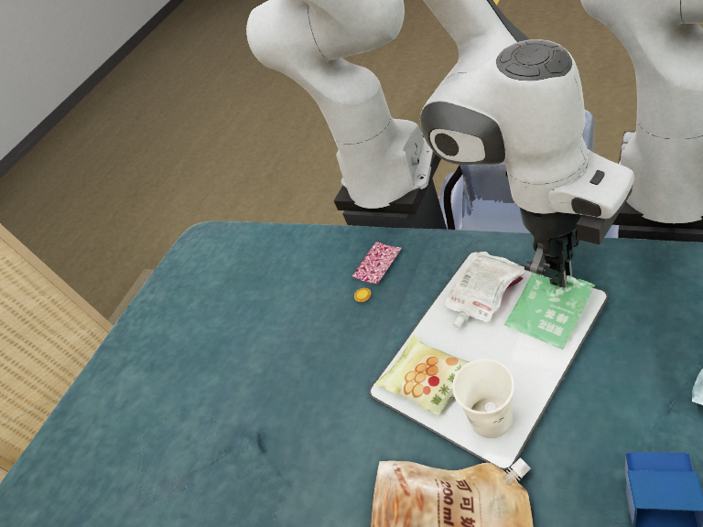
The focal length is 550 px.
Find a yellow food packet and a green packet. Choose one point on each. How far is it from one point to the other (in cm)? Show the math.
Yellow food packet: at (421, 371), depth ≈ 76.1 cm
Green packet: at (540, 304), depth ≈ 78.3 cm
Offset in the image plane ≈ 19.4 cm
Depth offset = 78.3 - 76.1 = 2.2 cm
Straight-line distance = sqrt(offset in the image plane^2 + depth offset^2) = sqrt(19.4^2 + 2.2^2) = 19.5 cm
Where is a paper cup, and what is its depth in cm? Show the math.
Location: (488, 377)
Edge pixels: (483, 358), (483, 437)
Size in pixels = 437 - 358 = 79 px
Real size ≈ 10.2 cm
Depth = focal length * real size / size in pixels = 550 * 10.2 / 79 = 71.0 cm
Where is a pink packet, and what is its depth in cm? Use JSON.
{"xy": [375, 269], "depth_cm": 96.7}
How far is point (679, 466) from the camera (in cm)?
55.6
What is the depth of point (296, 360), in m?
0.891
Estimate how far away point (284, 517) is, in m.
0.721
